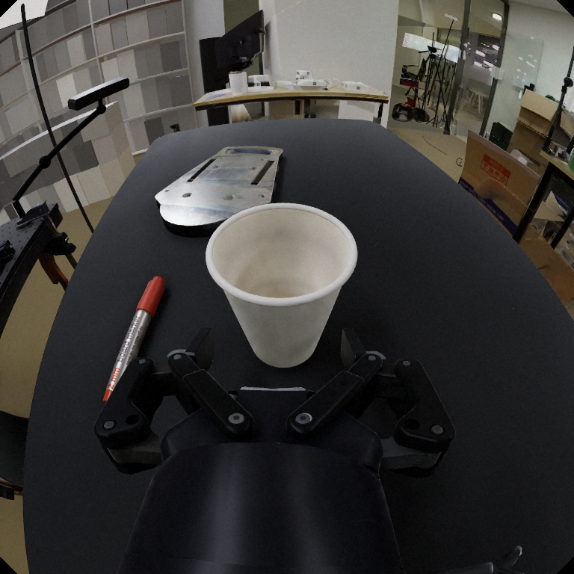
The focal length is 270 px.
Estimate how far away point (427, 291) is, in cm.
27.2
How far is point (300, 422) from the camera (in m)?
0.087
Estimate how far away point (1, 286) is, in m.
0.271
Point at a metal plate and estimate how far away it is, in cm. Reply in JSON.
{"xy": [200, 190], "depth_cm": 37.5}
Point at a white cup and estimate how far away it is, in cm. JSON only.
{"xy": [264, 282], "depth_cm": 22.7}
